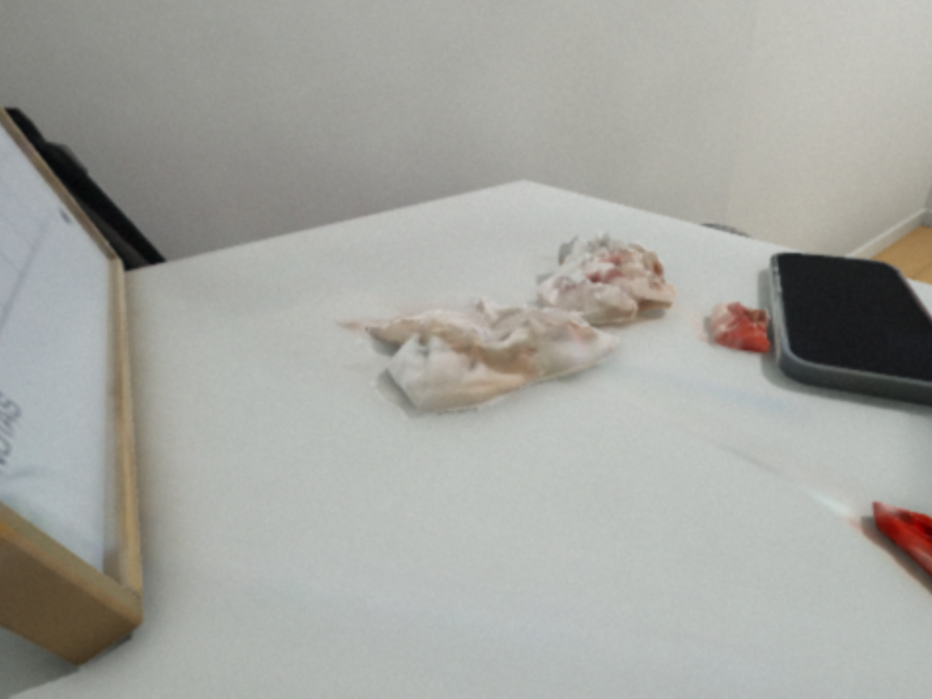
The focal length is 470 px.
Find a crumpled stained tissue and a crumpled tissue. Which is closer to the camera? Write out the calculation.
Crumpled stained tissue: pixel (600, 265), depth ~ 29.7 cm
Crumpled tissue: pixel (489, 343), depth ~ 23.4 cm
Comparison: 23.4 < 29.7
Closer: crumpled tissue
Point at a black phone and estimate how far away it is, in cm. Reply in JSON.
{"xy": [820, 306], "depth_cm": 27.1}
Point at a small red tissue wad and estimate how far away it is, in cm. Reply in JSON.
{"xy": [746, 330], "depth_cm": 25.4}
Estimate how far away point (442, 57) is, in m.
0.69
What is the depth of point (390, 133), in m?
0.68
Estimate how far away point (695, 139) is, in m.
1.13
